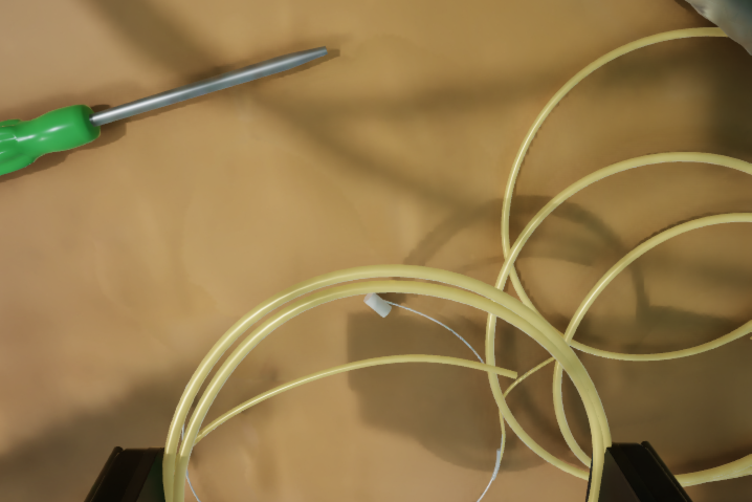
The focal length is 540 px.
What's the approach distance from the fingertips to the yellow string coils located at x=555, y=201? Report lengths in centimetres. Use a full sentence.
Ignoring sideways offset, the yellow string coils located at x=555, y=201 is ahead of the fingertips along the gripper's pointing direction by 4.1 cm.

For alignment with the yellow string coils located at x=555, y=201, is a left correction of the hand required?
No.

